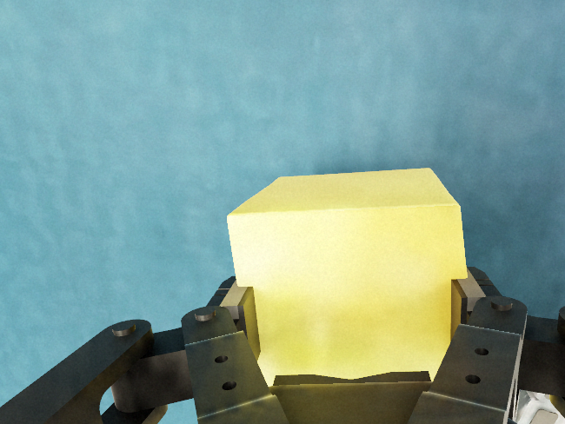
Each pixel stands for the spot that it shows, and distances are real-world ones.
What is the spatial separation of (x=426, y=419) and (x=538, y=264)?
20.9 centimetres

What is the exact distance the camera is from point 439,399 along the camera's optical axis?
0.06 metres

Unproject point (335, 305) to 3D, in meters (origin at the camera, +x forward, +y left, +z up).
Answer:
(0.129, -0.016, -0.028)

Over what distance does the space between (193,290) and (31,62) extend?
141mm

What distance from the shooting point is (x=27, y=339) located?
0.29 metres

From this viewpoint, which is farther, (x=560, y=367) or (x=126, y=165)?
(x=126, y=165)

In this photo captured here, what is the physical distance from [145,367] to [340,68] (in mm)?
168

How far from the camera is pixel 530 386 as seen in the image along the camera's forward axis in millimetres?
97

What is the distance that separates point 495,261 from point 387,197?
0.13m

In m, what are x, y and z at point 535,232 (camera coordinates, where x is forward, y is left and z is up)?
(0.224, -0.138, -0.011)

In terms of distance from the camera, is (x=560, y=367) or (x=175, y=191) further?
(x=175, y=191)

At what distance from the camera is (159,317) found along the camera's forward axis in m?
0.27

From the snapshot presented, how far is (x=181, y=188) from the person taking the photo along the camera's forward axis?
0.815 ft

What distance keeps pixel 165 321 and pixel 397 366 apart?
0.575 ft

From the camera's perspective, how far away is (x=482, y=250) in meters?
0.23

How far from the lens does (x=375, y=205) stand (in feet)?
0.41

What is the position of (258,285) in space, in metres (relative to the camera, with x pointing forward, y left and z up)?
(0.132, 0.007, -0.022)

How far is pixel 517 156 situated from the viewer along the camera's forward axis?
0.22m

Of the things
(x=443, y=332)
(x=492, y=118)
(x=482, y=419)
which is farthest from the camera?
(x=492, y=118)

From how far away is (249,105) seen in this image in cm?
23.2

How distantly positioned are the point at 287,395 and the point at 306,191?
8.4 centimetres

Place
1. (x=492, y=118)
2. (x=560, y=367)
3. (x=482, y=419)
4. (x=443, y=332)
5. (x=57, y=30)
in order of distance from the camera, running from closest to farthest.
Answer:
1. (x=482, y=419)
2. (x=560, y=367)
3. (x=443, y=332)
4. (x=492, y=118)
5. (x=57, y=30)
